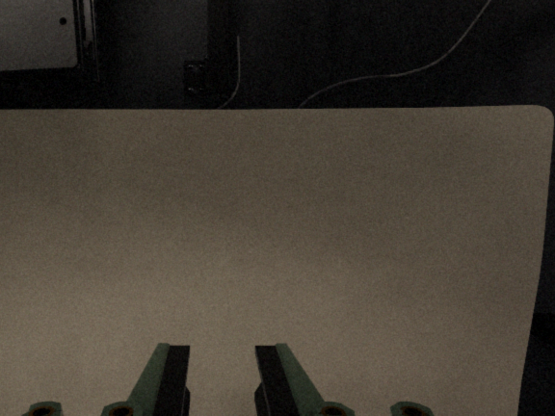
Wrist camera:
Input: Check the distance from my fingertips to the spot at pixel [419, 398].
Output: 163 mm, roughly.
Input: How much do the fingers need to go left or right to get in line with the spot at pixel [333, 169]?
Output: About 64 mm right.
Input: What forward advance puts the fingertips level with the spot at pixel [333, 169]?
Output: Close to 93 mm.
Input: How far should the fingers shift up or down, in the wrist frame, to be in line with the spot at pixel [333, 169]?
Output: Move 74 mm up.
